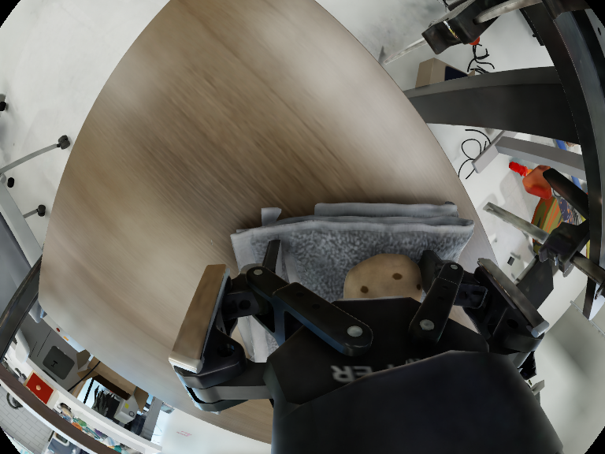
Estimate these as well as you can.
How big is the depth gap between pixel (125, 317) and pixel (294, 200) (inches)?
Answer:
Compared with pixel (294, 200), pixel (125, 317) is farther from the lens by 1.5 in.
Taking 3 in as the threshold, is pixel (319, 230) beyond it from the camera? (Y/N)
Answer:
Y
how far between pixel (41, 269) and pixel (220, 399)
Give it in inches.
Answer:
Taking depth into account, pixel (41, 269) and pixel (220, 399) are 11.5 in apart.
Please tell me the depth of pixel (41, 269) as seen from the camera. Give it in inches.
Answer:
Pixel (41, 269) appears at a camera distance of 6.7 in.
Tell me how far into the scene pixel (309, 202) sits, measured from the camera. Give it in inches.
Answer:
Along the camera's viewing axis, pixel (309, 202) is 6.2 in out.
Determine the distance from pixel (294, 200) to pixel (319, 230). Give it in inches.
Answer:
Straight-line distance, pixel (294, 200) to pixel (319, 230): 1.0 in.
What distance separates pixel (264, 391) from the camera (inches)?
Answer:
The image puts pixel (264, 391) at a depth of 2.7 in.
